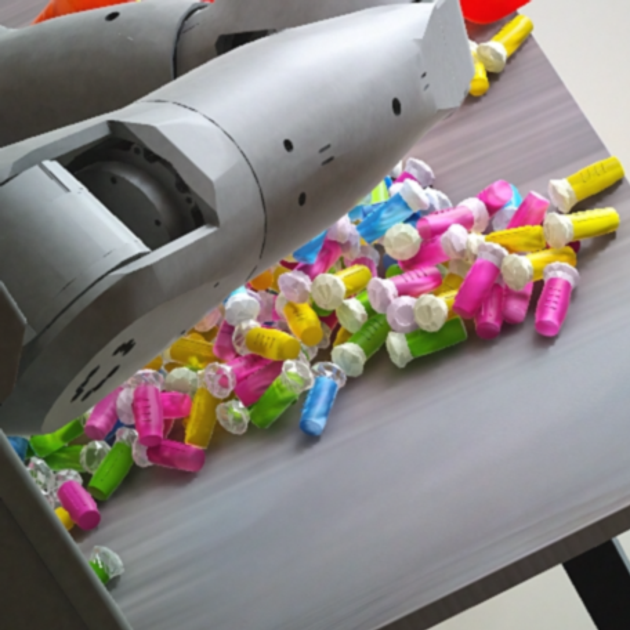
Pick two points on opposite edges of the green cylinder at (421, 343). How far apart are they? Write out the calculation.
Actual size ≈ 5.6 cm
Endpoints: (388, 351), (466, 333)
Size in the image = √((466 - 388)² + (351 - 333)²) = 80 px
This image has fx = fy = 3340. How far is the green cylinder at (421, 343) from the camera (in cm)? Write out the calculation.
Distance from the camera = focal length × actual size / size in the image = 3340 × 5.6 / 80 = 233.8 cm
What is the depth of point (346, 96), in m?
1.831
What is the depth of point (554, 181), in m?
2.403
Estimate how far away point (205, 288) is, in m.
1.706
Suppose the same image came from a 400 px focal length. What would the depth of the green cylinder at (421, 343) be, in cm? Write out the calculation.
Distance from the camera = focal length × actual size / size in the image = 400 × 5.6 / 80 = 28.0 cm
